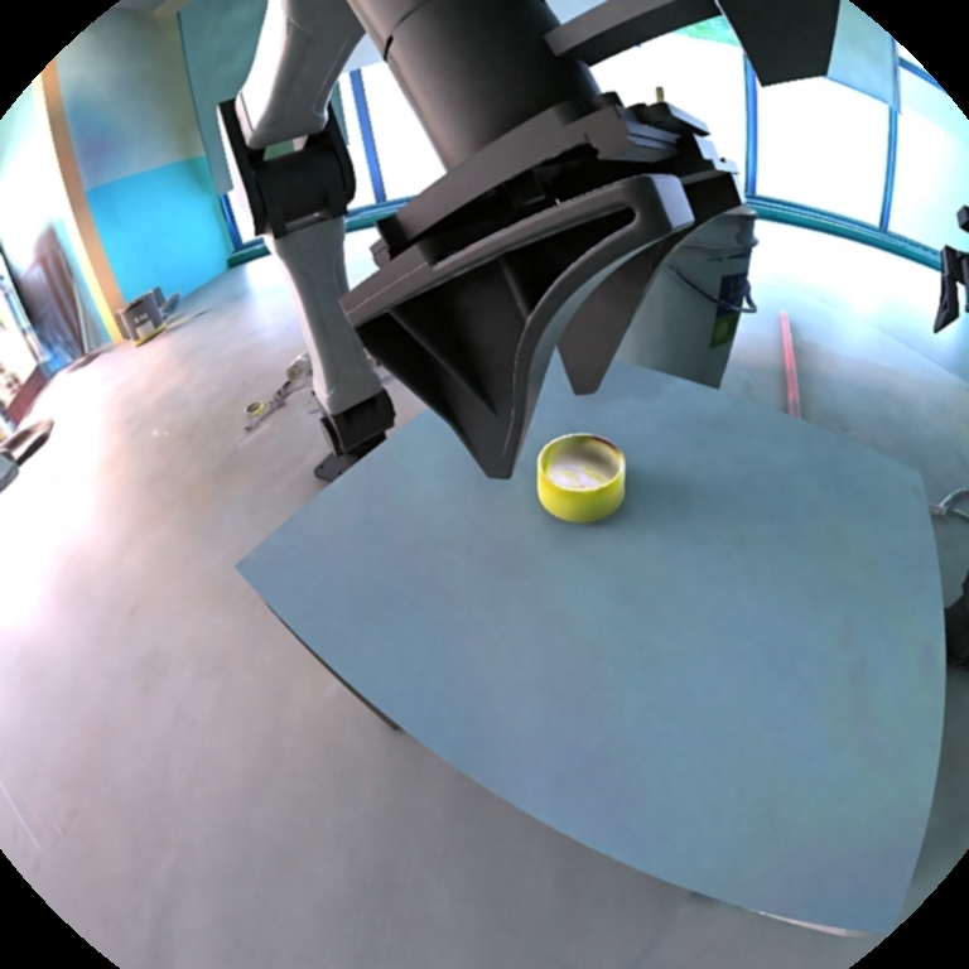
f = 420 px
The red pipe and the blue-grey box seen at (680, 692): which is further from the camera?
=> The red pipe.
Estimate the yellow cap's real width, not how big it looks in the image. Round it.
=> 0.04 m.
